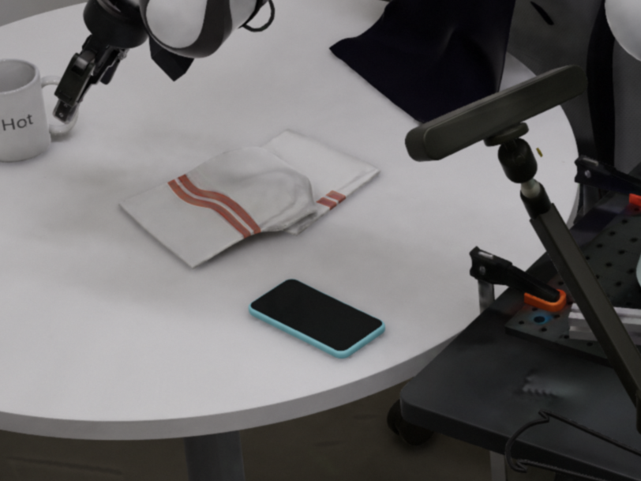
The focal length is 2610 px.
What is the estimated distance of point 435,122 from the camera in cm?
219.3

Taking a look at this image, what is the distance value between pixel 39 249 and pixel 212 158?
0.734 ft

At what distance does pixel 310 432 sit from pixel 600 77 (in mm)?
897

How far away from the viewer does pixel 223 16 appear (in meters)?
2.587

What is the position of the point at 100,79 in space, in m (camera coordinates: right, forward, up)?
(-0.236, 2.810, 0.173)

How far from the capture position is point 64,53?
10.658 feet

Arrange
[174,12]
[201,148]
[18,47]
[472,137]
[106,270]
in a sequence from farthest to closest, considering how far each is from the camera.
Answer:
[18,47], [201,148], [106,270], [174,12], [472,137]

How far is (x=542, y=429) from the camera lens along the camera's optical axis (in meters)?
2.421

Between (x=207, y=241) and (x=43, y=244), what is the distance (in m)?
0.187

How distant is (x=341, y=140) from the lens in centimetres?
302.8

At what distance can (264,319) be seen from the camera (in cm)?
273.2

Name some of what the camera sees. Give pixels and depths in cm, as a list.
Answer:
- phone (279,307): 274.0 cm
- white dish towel (288,167): 292.3 cm
- white mug (20,113): 300.8 cm

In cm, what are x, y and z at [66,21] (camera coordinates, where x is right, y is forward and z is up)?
(-32.2, 331.6, 27.8)

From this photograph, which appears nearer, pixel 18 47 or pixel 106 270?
pixel 106 270

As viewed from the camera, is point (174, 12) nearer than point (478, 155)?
Yes

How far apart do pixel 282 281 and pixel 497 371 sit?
37.3cm

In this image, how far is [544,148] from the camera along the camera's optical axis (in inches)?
117.36

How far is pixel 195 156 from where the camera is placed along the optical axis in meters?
3.022
